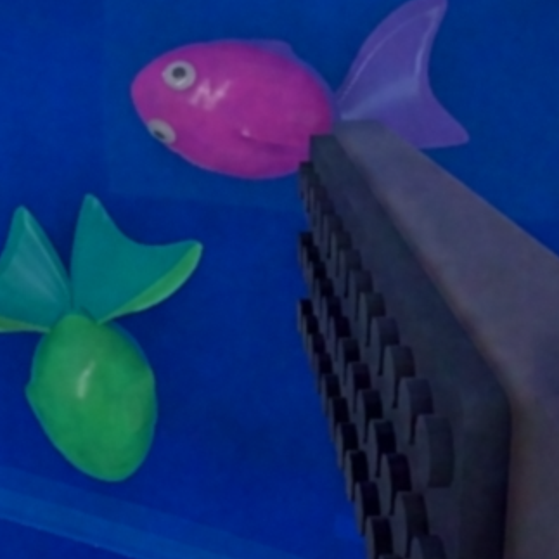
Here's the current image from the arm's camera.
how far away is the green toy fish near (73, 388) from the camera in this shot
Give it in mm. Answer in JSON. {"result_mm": 153}
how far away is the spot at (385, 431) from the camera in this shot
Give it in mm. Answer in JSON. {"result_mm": 65}
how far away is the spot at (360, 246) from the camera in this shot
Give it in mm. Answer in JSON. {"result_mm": 75}
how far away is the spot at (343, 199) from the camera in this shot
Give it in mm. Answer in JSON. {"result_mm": 82}
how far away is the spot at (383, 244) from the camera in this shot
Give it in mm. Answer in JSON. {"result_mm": 70}
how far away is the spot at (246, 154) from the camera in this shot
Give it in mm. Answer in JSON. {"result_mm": 138}
